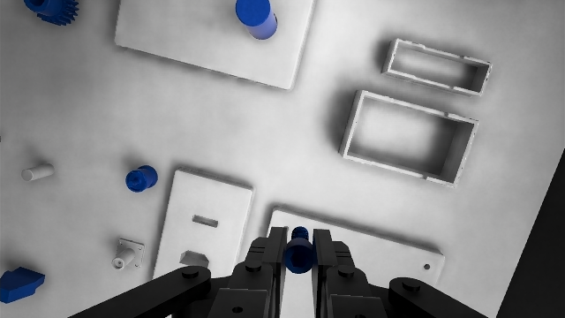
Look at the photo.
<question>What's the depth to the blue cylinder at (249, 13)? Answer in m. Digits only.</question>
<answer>0.162</answer>
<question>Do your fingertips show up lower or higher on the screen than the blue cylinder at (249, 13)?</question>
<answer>Lower.</answer>
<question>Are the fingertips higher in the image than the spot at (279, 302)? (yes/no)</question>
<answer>Yes.</answer>
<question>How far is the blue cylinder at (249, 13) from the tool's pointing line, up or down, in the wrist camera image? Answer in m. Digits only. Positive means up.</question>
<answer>+0.103</answer>
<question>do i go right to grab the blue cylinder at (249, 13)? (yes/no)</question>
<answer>No.</answer>
